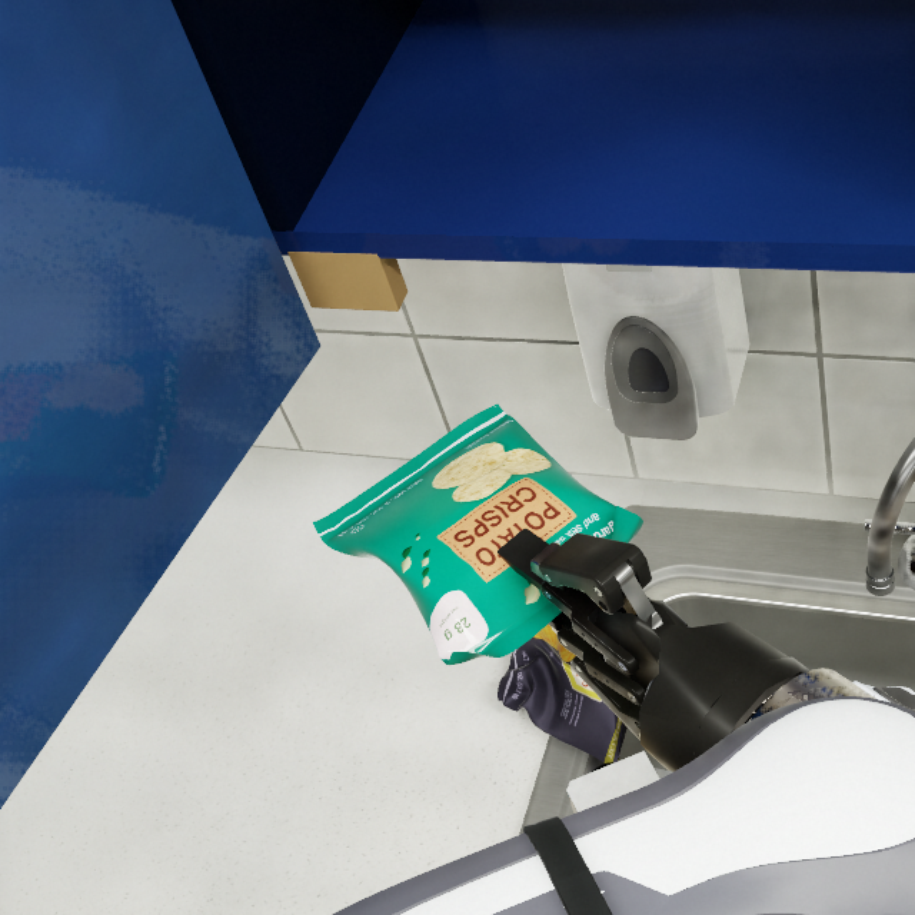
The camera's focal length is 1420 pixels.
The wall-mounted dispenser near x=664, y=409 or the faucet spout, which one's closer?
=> the faucet spout
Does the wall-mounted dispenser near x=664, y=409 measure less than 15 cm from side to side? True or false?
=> true
